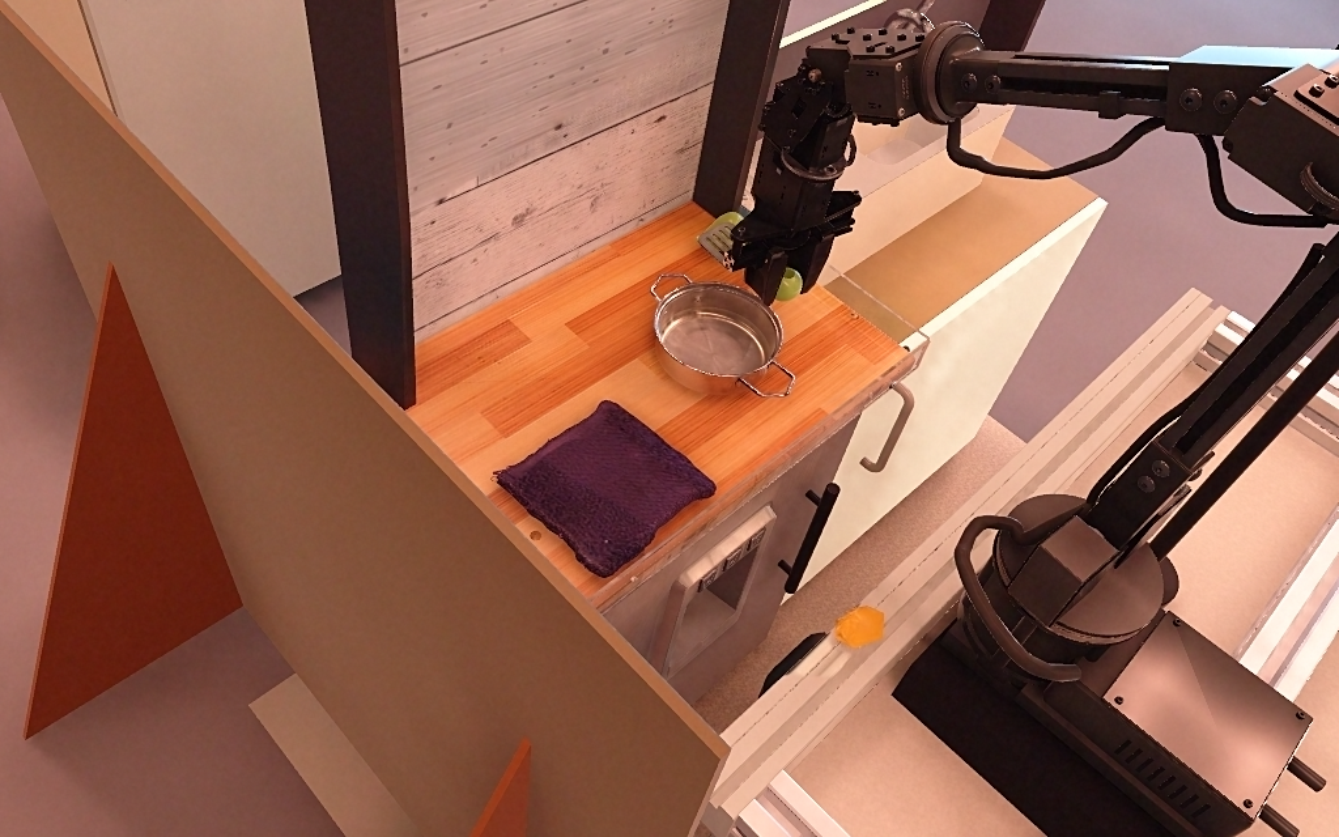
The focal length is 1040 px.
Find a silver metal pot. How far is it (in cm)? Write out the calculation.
Location: (725, 349)
Edge pixels: (655, 332), (782, 338)
Apparent size = √((782 - 655)² + (338 - 332)²) = 127 px
Real size ≈ 9.7 cm
Depth = focal length × real size / apparent size = 1040 × 9.7 / 127 = 79.4 cm
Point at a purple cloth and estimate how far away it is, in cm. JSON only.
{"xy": [587, 489], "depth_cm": 68.4}
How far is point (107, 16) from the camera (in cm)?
100.8
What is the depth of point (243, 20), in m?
1.111
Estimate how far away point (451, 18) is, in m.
0.596
